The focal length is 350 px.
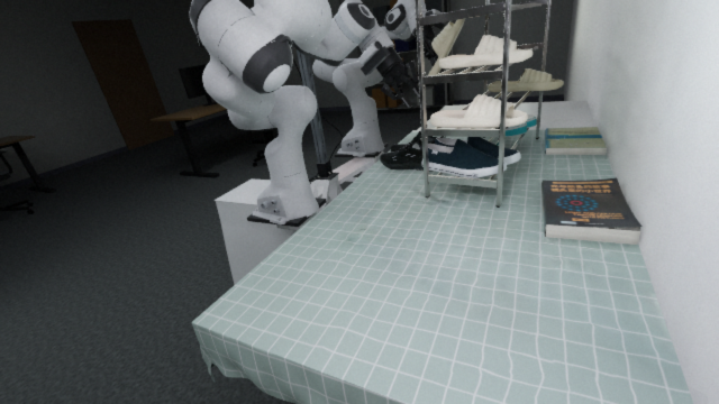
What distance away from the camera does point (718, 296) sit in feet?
1.35

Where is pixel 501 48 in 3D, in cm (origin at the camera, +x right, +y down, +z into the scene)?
(39.0, -42.1, 94.8)

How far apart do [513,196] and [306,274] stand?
2.099 ft

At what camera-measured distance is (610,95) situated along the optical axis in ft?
4.05

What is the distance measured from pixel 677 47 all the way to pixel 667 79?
0.194ft

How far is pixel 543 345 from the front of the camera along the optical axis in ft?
1.83

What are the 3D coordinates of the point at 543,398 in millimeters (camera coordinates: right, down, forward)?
(256, 274, 480)

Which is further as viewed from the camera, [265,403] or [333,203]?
[265,403]

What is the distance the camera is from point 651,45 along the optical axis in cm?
78.4

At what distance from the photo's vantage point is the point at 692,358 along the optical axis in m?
0.46

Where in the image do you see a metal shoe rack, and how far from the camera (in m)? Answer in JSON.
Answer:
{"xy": [444, 79], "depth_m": 0.909}

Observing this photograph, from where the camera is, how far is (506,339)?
0.58 m

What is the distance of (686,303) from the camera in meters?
0.49

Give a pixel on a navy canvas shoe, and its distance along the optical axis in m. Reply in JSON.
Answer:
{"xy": [465, 156], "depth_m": 1.007}

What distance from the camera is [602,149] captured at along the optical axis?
1.19 m

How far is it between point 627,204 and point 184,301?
212.8 cm

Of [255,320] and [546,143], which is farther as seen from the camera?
[546,143]

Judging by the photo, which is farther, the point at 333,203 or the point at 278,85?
the point at 333,203

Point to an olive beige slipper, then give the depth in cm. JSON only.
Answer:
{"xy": [527, 83], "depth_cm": 127.2}

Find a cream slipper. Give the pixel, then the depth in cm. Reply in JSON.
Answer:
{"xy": [481, 55], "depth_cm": 97.3}

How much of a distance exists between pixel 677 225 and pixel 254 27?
2.566 feet
